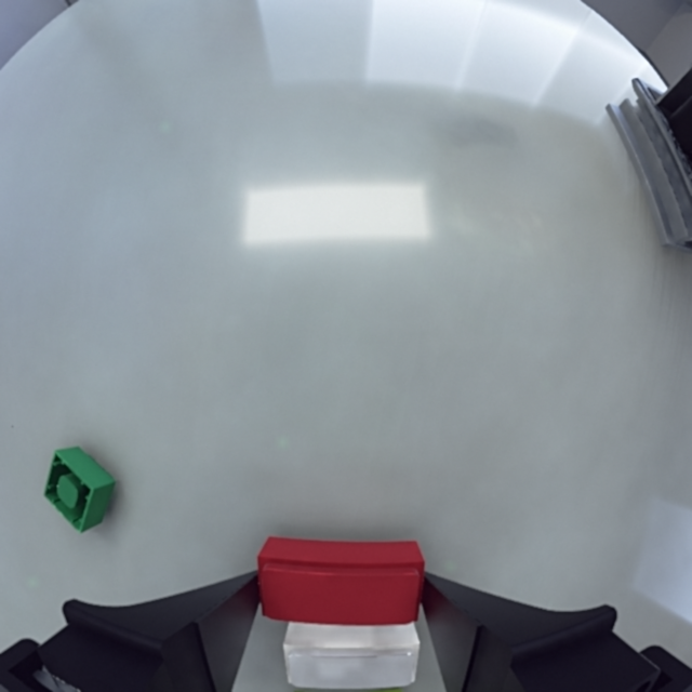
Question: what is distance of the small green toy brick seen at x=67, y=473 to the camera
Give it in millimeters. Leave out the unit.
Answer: 132

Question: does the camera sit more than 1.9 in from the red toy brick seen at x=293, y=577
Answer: yes

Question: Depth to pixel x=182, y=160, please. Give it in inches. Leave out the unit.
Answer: 6.5

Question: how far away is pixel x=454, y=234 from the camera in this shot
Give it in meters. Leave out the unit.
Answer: 0.157

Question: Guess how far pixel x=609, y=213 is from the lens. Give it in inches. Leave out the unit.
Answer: 6.3

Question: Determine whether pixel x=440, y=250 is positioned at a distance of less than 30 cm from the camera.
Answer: yes

